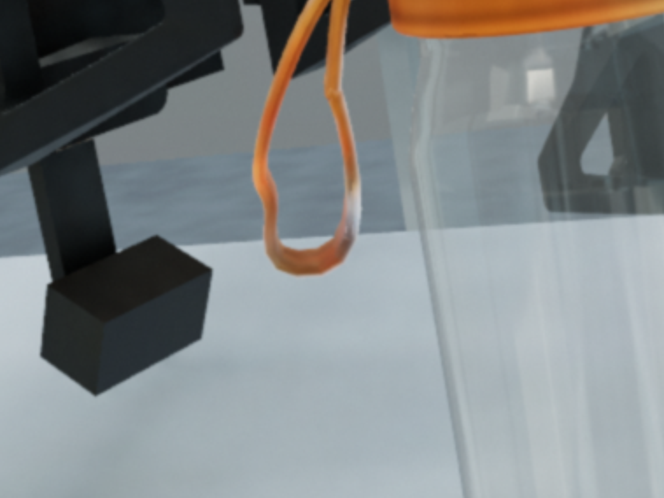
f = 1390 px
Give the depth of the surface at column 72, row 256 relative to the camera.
38.0 cm
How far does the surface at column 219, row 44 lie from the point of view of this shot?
26.6 cm
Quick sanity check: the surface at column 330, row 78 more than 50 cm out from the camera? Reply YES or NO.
NO
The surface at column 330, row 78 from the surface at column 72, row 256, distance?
14.4 cm
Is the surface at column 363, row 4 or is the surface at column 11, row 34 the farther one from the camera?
the surface at column 363, row 4
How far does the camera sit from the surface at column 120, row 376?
37.4 cm
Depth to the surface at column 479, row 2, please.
23.6 cm
